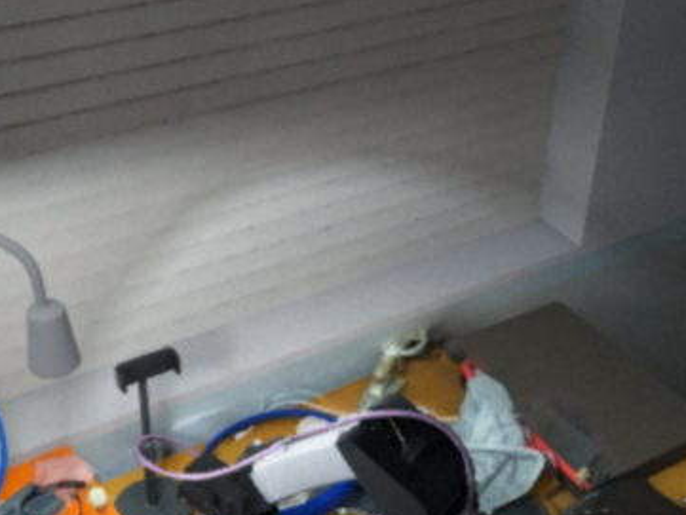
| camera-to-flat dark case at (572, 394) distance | 175 cm |
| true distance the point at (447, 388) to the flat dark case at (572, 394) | 21 cm |
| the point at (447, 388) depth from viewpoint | 182 cm |
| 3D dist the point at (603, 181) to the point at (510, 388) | 44 cm |
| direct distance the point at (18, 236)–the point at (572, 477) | 85 cm |
